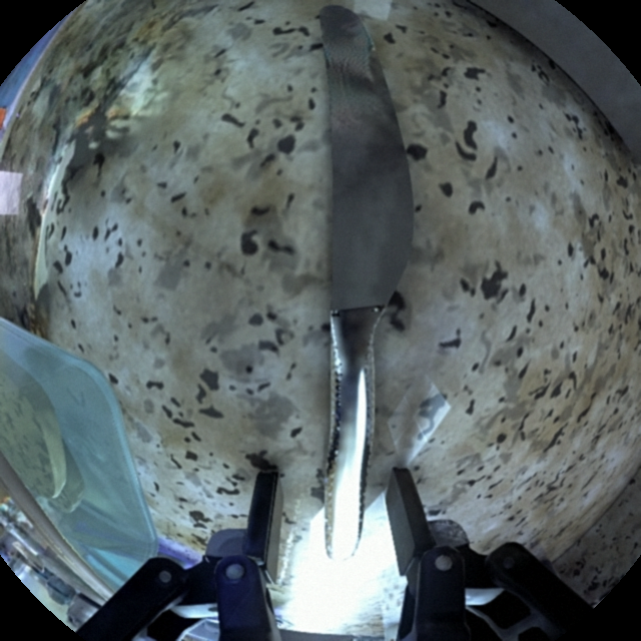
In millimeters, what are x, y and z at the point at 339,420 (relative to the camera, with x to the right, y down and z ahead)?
(6, 30, 79)

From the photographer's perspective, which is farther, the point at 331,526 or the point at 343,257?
the point at 331,526

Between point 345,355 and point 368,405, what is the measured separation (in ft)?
0.06

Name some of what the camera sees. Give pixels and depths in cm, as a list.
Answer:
- table knife (382,160): 6.3 cm

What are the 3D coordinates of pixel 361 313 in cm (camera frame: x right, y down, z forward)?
(1.1, -0.2, 7.2)

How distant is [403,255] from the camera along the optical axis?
0.226ft

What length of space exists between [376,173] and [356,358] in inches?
1.97

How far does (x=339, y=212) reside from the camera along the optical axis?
0.07 meters

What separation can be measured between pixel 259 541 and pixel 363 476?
1.68 inches

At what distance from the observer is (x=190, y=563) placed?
119 millimetres

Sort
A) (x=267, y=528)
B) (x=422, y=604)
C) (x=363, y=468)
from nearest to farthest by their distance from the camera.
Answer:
(x=422, y=604) → (x=267, y=528) → (x=363, y=468)

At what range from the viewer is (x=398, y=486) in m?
0.08

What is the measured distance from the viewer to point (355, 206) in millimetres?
66

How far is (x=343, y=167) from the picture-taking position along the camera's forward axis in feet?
0.21

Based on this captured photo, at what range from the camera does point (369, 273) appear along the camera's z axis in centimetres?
7.0

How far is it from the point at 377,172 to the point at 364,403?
65mm

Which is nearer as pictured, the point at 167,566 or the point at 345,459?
the point at 167,566

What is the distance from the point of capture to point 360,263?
70 mm
